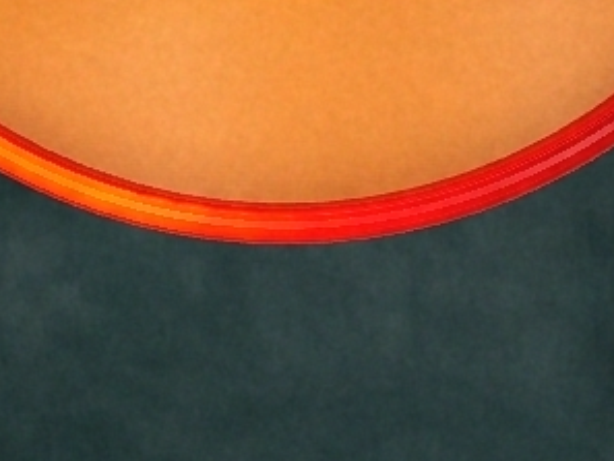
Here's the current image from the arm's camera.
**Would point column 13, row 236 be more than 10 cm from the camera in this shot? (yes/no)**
yes

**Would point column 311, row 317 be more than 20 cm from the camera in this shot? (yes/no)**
yes

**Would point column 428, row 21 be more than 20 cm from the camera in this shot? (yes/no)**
no

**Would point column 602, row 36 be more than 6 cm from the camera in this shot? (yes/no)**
yes

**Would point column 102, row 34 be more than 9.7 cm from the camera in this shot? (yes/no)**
yes

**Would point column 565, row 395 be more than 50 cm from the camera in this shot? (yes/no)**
no

